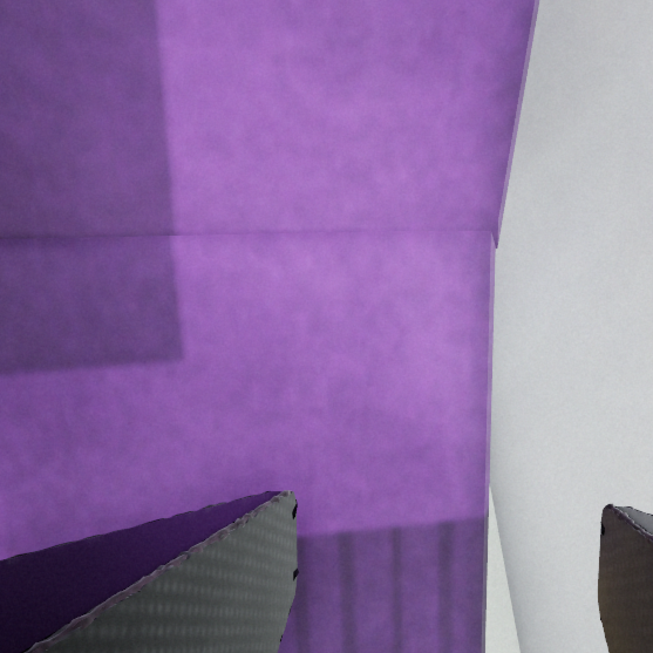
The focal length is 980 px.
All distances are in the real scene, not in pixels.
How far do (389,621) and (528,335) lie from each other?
0.796 meters

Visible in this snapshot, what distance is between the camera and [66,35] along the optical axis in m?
0.102

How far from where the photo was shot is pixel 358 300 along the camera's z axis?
0.125 meters

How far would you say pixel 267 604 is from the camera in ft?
0.340

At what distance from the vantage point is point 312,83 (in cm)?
10.7

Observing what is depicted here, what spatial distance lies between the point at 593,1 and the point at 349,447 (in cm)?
106.4

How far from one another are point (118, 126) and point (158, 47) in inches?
0.41

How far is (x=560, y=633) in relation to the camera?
736 mm

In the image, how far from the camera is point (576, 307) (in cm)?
88.2

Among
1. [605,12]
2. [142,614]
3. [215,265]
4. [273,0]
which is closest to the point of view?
[142,614]

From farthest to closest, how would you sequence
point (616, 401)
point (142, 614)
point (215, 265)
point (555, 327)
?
point (555, 327), point (616, 401), point (215, 265), point (142, 614)

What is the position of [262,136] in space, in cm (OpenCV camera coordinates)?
(-0.7, -2.2, 11.1)

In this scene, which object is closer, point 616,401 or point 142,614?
point 142,614

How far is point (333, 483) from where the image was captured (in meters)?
0.135

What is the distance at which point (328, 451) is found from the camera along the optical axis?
13.3 cm

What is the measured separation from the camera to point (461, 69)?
0.353ft

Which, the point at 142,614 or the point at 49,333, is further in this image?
the point at 49,333

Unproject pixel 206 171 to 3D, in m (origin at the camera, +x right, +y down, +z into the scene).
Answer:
(-0.014, -0.018, 0.113)

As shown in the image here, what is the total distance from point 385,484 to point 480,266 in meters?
0.034

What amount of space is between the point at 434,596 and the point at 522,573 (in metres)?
0.684

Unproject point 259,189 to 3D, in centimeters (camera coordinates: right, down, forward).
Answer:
(-0.8, -1.6, 11.6)
